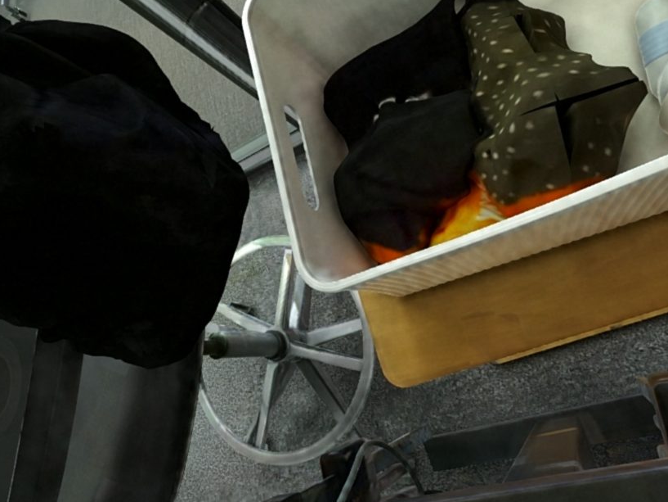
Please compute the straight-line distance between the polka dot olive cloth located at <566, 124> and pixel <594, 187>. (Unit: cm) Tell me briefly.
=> Just about 11.5 centimeters.
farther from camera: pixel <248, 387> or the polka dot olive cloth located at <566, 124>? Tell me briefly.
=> Looks like pixel <248, 387>.
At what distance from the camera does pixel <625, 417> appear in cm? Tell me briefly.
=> About 83.7 centimeters from the camera.
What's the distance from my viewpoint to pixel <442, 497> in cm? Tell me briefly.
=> Approximately 27.5 centimeters.
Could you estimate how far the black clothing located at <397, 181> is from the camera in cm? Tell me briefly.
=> Somewhere near 39.4 centimeters.
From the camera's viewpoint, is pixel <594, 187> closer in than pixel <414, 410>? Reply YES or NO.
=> YES
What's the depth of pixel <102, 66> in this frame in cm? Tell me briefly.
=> It's roughly 35.8 centimeters from the lens.
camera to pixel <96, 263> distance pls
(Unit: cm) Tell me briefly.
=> Roughly 33.0 centimeters from the viewpoint.
